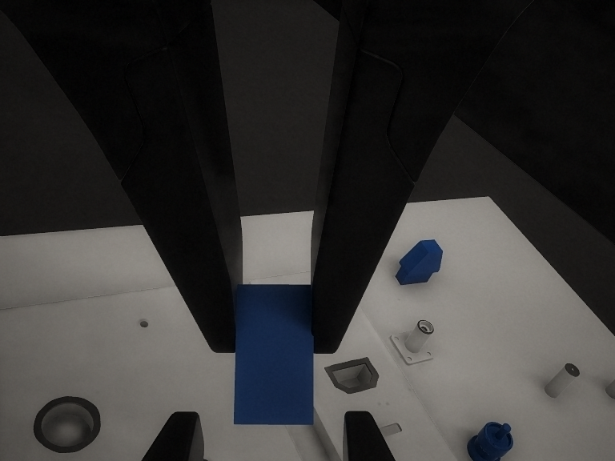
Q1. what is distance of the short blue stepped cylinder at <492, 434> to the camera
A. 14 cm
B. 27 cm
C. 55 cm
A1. B. 27 cm

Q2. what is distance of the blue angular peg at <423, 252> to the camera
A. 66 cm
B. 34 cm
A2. B. 34 cm

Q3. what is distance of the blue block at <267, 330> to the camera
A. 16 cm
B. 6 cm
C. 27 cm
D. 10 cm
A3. D. 10 cm

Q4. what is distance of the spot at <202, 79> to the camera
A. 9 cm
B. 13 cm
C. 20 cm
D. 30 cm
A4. A. 9 cm

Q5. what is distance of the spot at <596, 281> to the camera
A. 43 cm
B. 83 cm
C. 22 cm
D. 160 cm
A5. A. 43 cm

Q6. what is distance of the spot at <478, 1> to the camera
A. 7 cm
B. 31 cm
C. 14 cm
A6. A. 7 cm

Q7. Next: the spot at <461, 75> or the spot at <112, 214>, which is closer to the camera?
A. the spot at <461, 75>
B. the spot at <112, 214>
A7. A. the spot at <461, 75>

